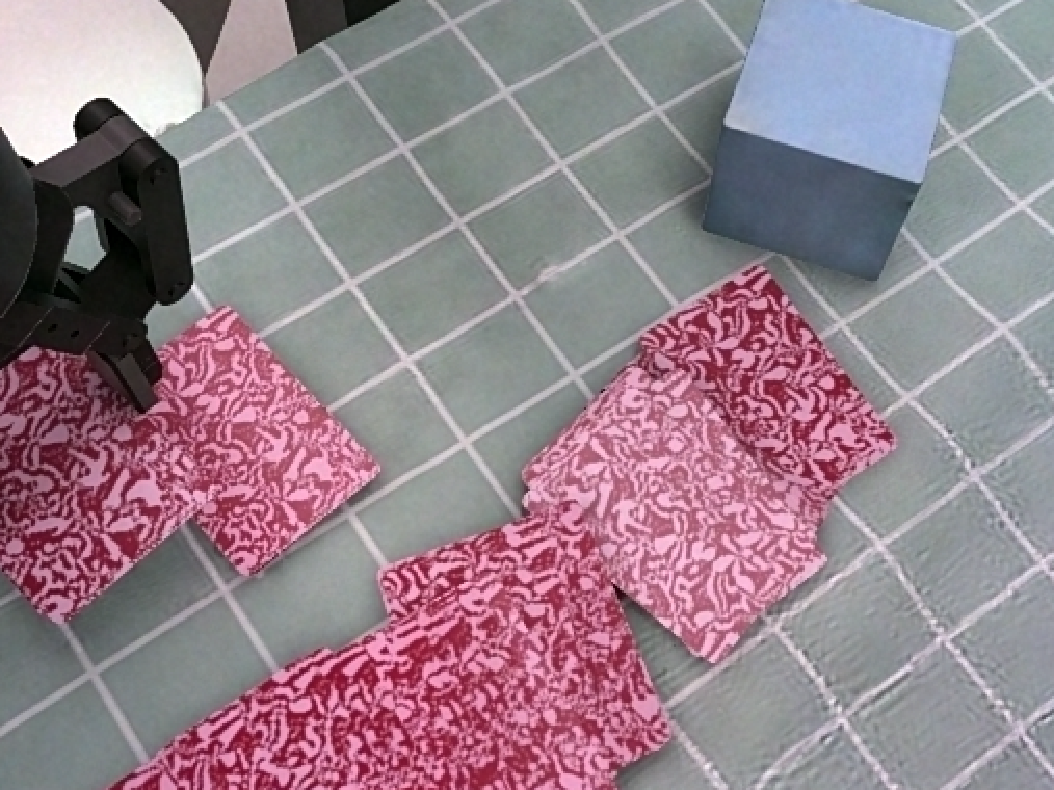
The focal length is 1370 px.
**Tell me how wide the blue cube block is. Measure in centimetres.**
The blue cube block: about 7.1 cm.

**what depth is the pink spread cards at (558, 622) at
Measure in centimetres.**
It's about 45.3 cm away.

